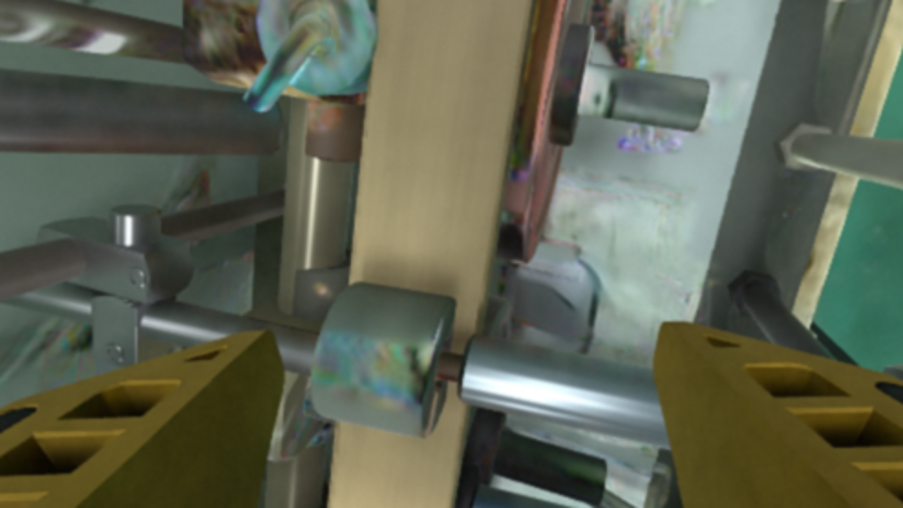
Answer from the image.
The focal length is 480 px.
> So if I just push forward from here, do I pass within 0.4 in of the tan wooden board seen at column 419, row 187?
no
> How long is a straight line from the fingertips to point column 457, row 198? Answer in a sentence.
The Euclidean distance from the gripper fingertips to point column 457, row 198 is 3.4 in.
> Work out how much the end effector should move sideways and vertically to point at point column 17, row 84. Answer in a sentence.
To point right at point column 17, row 84, I need to shift 5.1 in to the left and 1.3 in up.
> Is the gripper pointing at point column 468, row 254 tightly enough, meaning within 0.55 in?
no
> How far ahead of the fingertips is point column 17, row 84, measured along the gripper's pointing direction? Answer in a sentence.
Depth-wise, along the approach, point column 17, row 84 lies in front of the fingers by 2.7 in.
